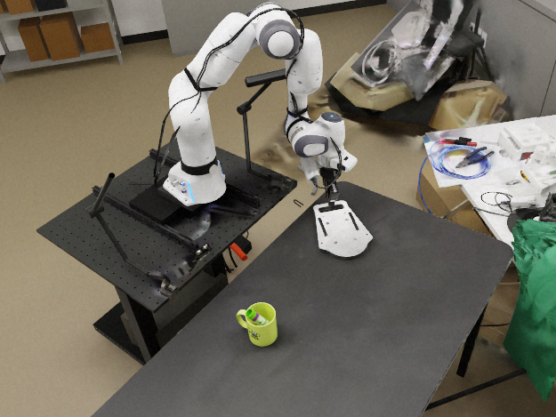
* **the pliers at x=465, y=159 depth:** 2.13m.
* **the silver metal plate at x=342, y=229/the surface at x=172, y=340 closer to camera:** The surface at x=172, y=340.
* **camera-to-yellow-green mug at x=264, y=332 distance:** 1.48m.
* **spatial distance the pliers at x=465, y=159 to the surface at x=80, y=294:** 1.92m.
* **the surface at x=522, y=400 depth:** 2.08m.
* **which farther the surface at x=137, y=170 or the surface at x=80, y=294:** The surface at x=80, y=294.
* **the silver metal plate at x=342, y=229 to the yellow-green mug at x=264, y=332 straight line:** 0.52m.
* **larger camera distance the surface at x=130, y=252 or the surface at x=423, y=380:** The surface at x=130, y=252.
